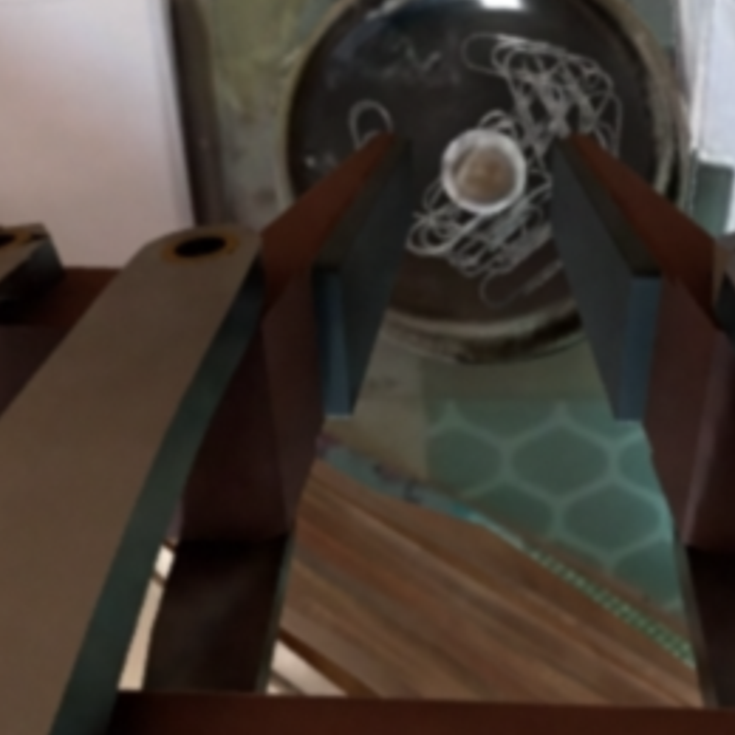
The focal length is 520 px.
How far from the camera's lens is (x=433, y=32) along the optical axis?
10.0 centimetres

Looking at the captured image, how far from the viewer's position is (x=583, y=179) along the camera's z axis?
70mm

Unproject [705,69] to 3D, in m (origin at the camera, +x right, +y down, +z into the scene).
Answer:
(0.070, -0.061, 0.082)

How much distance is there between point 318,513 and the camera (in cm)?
15.3

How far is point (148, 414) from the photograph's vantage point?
0.100 feet

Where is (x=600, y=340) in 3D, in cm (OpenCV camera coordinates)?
(3.0, -0.5, 6.4)

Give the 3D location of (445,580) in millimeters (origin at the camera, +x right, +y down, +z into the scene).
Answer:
(23, 44, 154)

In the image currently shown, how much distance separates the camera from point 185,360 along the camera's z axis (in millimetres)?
34

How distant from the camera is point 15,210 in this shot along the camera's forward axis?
0.144 metres

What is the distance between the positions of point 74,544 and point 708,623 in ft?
0.150

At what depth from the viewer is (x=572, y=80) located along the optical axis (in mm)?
97

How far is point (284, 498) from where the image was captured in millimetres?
56

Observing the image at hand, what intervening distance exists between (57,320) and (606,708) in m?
0.044

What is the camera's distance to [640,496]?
0.157m

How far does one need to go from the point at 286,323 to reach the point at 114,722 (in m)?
0.030
